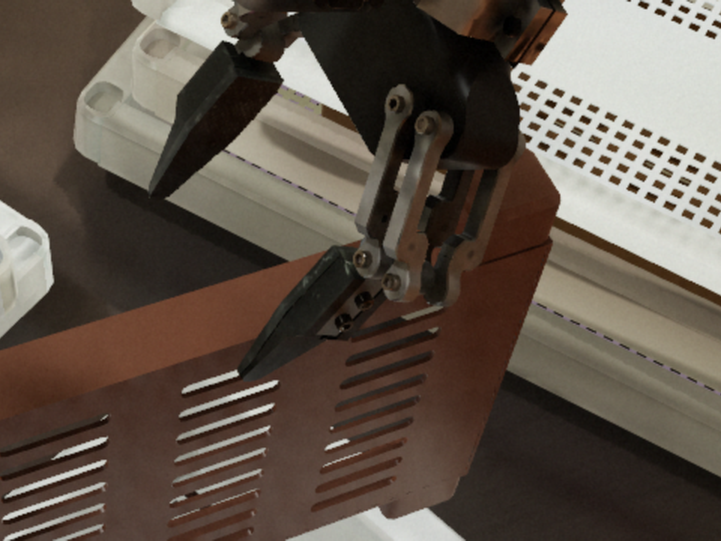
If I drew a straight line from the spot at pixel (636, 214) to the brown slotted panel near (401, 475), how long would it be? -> 23.8 centimeters.
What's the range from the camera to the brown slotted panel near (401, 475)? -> 73.8 centimeters.
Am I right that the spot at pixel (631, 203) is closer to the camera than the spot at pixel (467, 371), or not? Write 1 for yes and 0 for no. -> 0
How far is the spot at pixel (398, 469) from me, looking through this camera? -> 73.1 centimeters.
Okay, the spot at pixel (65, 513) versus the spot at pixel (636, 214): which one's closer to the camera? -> The spot at pixel (65, 513).
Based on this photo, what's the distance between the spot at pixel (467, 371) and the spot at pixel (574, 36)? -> 40.4 centimeters.
